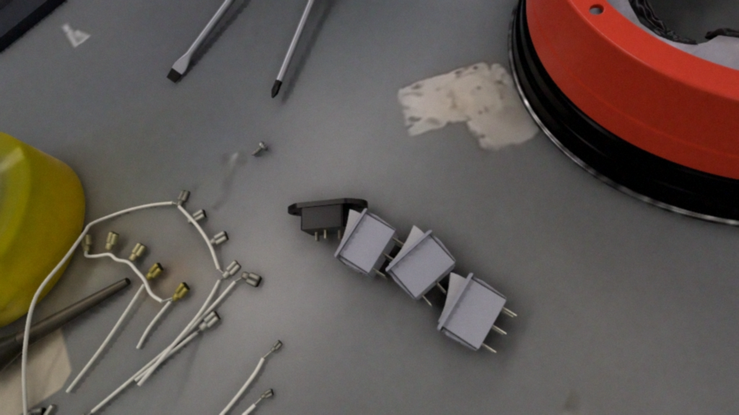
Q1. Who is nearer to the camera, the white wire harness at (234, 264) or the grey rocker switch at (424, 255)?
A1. The grey rocker switch.

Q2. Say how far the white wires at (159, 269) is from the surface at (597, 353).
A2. 0.251 metres.

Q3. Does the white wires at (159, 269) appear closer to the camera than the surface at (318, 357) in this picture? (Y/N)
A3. N.

